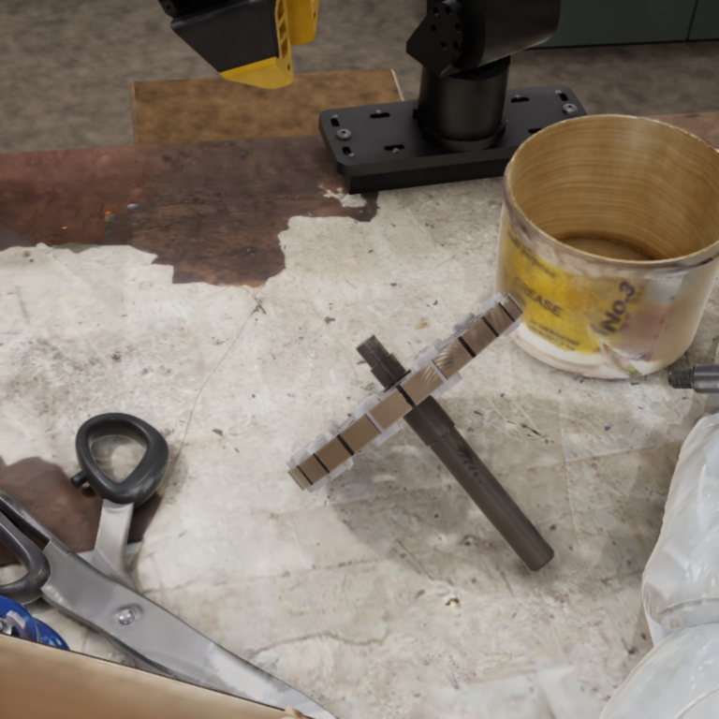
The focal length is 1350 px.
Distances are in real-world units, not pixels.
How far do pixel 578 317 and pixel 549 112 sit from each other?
24.9 cm

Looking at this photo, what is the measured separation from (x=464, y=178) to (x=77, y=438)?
0.370 meters

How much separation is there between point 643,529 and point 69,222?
1.463 feet

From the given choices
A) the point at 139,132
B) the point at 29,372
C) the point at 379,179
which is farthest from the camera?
the point at 139,132

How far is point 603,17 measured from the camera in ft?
8.477

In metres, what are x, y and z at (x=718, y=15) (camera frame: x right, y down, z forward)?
(0.698, -0.669, 2.625)

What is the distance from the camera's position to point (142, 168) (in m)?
0.989

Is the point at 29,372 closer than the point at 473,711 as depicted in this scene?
No

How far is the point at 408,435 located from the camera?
0.818 metres

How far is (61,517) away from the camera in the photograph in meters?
0.761

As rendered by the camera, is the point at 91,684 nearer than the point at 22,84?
Yes

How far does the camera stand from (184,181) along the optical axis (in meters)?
0.981

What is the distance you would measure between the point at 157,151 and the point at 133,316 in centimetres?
18.0

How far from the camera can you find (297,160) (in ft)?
3.299

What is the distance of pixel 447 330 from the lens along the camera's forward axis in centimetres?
88.5

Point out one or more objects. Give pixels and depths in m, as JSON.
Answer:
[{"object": "segmented disc", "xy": [455, 351], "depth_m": 0.674}, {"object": "scissors", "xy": [139, 626], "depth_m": 0.702}, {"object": "round tub", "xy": [599, 257], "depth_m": 0.786}]

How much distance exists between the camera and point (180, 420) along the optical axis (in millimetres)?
817

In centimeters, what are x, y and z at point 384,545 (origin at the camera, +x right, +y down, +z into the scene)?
(1.4, 10.4, 75.9)
